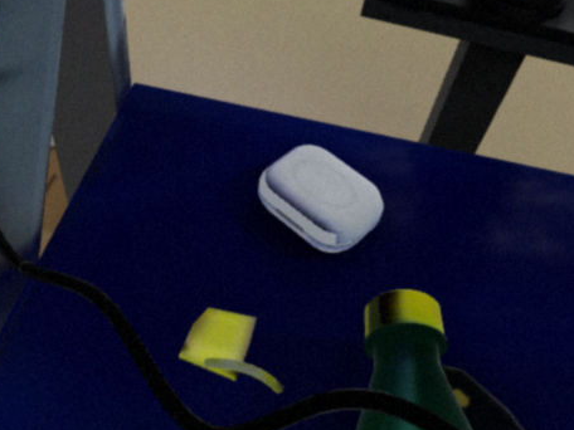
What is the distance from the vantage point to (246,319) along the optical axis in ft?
0.601

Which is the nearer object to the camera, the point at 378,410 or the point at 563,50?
the point at 378,410

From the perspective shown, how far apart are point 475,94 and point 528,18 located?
8.3 cm

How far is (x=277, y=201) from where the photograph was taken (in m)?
0.298

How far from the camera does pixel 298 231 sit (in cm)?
29.8

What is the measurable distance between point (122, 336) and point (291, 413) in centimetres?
5.2

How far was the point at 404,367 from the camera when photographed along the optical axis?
0.222 m

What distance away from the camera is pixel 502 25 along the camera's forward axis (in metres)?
0.422

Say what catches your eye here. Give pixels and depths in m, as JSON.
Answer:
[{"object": "white earbud case", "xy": [344, 200], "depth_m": 0.297}, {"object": "black cable", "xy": [371, 399], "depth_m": 0.129}]

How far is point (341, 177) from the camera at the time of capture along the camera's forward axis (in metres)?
0.306

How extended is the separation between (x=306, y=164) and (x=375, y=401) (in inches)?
7.55

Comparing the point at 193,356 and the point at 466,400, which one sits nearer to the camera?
the point at 193,356

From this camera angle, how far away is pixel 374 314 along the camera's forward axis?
24.2 cm

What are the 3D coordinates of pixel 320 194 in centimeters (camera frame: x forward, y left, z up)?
(29.8, -1.6, 1.0)

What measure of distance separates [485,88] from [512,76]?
23 mm

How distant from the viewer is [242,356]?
0.158 metres

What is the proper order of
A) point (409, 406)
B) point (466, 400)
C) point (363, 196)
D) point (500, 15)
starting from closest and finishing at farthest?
point (409, 406) → point (466, 400) → point (363, 196) → point (500, 15)

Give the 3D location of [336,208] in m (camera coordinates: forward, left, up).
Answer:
(0.294, -0.024, 0.003)
